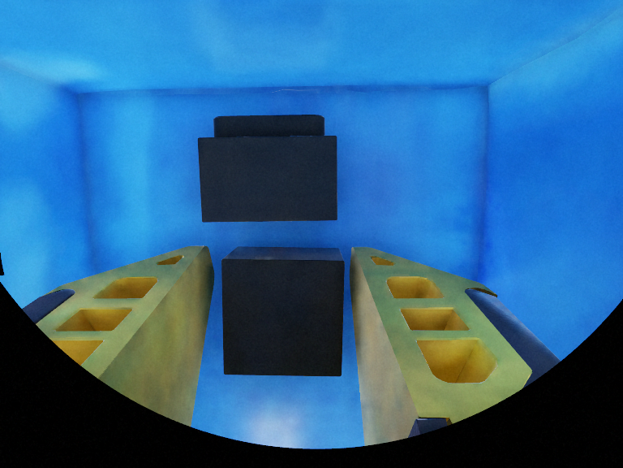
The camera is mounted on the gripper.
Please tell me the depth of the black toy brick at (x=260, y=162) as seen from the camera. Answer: 8 centimetres
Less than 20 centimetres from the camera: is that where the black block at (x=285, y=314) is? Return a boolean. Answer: true
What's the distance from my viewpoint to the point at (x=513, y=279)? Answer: 10 centimetres
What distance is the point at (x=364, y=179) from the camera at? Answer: 12 centimetres
